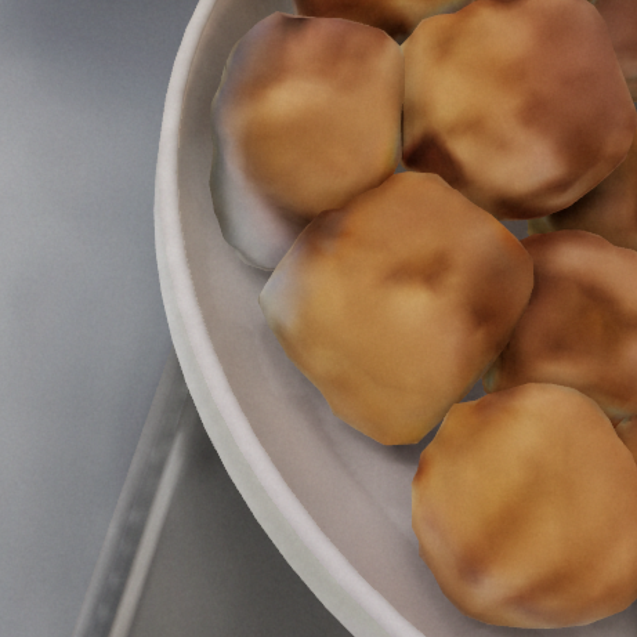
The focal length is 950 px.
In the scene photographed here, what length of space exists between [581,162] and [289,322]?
2.55 inches

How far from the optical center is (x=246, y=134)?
19.1 centimetres

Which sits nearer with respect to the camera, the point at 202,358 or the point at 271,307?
the point at 202,358

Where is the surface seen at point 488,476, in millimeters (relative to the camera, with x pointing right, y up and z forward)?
(30, -27, 169)

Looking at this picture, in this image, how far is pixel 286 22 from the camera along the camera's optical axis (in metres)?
0.197

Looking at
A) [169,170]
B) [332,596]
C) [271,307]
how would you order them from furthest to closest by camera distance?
1. [271,307]
2. [169,170]
3. [332,596]

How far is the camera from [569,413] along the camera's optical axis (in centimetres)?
17.4

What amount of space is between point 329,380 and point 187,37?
7.3cm

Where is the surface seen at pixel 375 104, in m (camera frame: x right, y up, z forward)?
(0.011, 0.043, 0.190)

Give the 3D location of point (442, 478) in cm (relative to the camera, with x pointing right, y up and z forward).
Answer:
(2.2, -2.9, 17.4)

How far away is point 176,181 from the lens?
0.561 feet

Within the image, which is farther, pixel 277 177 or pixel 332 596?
pixel 277 177

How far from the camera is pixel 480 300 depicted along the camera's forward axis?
182 mm

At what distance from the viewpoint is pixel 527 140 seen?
7.22 inches

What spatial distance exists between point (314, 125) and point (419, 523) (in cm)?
7.9

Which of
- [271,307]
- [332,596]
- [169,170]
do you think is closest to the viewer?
[332,596]

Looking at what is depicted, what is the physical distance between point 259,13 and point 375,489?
0.363 feet

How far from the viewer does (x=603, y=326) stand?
0.612 ft

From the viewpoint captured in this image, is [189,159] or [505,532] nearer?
[505,532]

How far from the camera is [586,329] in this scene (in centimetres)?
18.6

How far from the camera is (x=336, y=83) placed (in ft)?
0.629

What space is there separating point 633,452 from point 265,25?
0.114m

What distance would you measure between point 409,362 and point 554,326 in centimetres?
3.1
